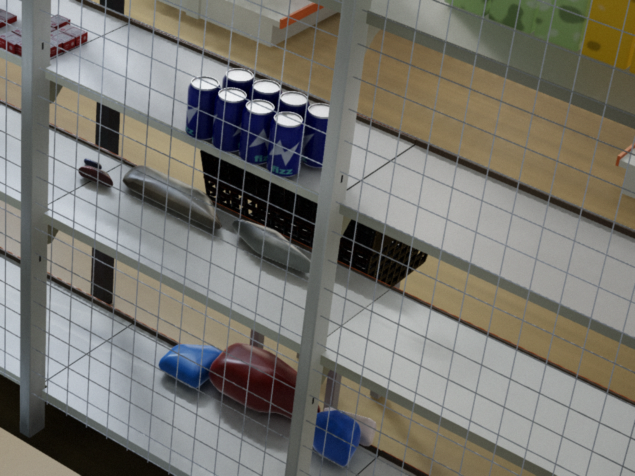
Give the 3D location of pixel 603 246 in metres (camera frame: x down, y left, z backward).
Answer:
(0.016, -0.537, -3.071)

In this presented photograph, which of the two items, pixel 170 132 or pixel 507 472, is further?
pixel 507 472

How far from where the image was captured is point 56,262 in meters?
4.584

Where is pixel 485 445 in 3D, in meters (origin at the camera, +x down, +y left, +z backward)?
(0.399, -0.322, -3.140)

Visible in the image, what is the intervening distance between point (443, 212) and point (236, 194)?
90.2 cm

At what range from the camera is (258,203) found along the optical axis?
3.714 m

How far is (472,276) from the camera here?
15.531 ft

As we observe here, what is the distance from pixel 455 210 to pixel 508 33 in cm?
40.3

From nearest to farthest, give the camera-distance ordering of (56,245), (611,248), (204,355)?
1. (611,248)
2. (204,355)
3. (56,245)

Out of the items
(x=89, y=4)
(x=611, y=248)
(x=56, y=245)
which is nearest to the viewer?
(x=611, y=248)

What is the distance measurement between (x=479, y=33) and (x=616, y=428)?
0.859 meters

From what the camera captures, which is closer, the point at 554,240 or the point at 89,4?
the point at 554,240

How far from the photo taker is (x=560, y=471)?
3.073m

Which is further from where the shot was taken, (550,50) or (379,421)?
(379,421)

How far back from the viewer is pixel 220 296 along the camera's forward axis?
344.0 cm

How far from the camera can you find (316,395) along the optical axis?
336.9 centimetres

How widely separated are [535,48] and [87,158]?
138.2cm

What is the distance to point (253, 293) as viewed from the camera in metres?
3.461

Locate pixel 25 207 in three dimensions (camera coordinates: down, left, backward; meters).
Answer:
(-0.068, 0.645, -3.607)

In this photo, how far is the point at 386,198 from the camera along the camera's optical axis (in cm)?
313.8

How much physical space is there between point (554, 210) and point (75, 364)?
1.399 meters

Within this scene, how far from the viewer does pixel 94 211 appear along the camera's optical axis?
366.6 cm

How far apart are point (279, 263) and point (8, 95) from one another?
208.5 cm
